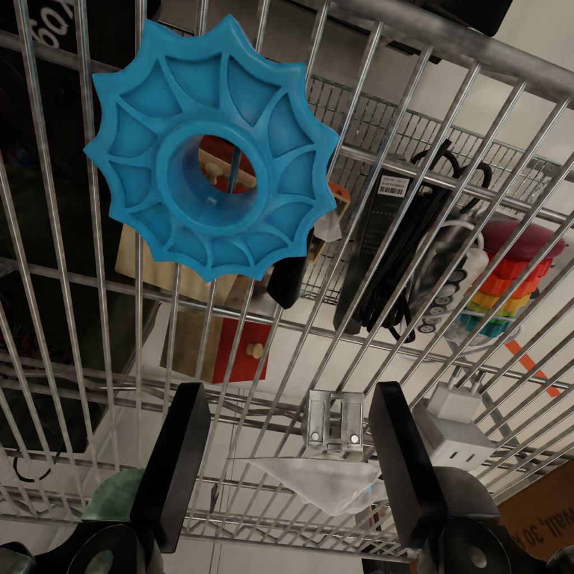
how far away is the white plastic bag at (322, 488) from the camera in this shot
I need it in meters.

It's about 0.202 m away.

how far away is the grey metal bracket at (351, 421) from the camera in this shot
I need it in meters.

It's about 0.205 m away.

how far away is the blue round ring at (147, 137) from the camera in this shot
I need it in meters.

It's about 0.092 m away.

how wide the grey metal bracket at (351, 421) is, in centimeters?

That'd be about 4.5 cm.

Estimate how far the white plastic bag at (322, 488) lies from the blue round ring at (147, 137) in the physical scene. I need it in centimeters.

Around 22.6 cm.

